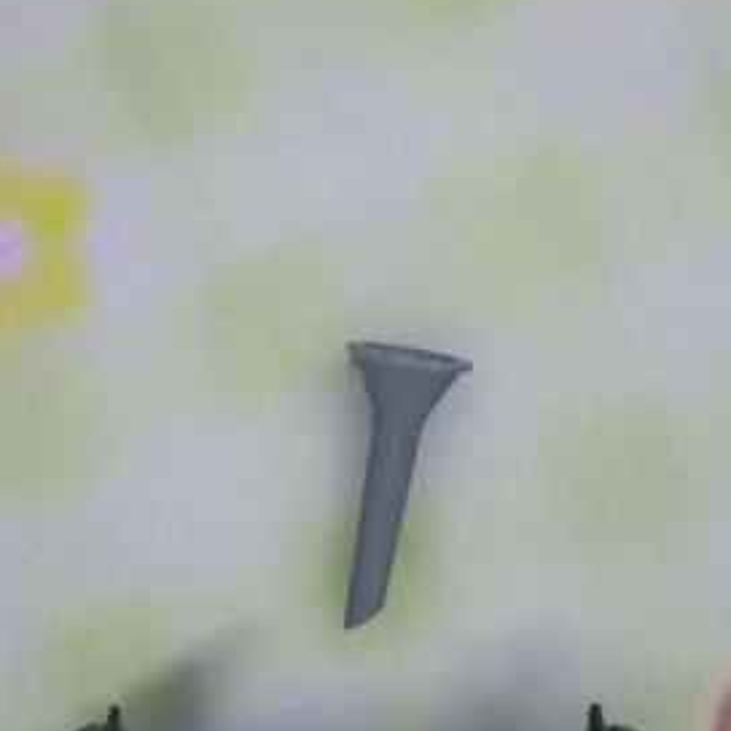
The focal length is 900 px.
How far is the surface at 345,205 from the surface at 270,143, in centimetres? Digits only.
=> 1.6
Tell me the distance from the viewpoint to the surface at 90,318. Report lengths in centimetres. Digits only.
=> 15.5
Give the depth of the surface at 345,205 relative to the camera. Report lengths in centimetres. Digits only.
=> 15.6
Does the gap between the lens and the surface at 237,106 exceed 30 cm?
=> No
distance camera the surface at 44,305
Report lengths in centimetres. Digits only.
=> 15.6
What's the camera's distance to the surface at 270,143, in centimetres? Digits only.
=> 15.7
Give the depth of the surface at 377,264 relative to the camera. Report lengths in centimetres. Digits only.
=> 15.5
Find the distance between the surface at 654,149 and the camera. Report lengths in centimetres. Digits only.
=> 15.6
